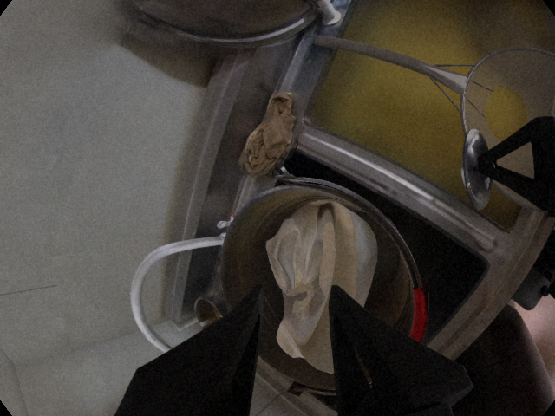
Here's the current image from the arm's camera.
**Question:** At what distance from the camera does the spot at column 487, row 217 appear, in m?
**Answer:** approx. 0.243m

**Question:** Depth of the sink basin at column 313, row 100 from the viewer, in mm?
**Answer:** approx. 403mm

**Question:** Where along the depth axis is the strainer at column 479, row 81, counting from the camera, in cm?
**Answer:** approx. 22.6cm

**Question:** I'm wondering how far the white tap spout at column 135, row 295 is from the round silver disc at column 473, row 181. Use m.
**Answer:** approx. 0.438m

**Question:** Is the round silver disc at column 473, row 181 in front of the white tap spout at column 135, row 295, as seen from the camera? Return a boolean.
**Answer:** true

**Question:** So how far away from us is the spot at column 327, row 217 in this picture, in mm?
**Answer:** approx. 281mm

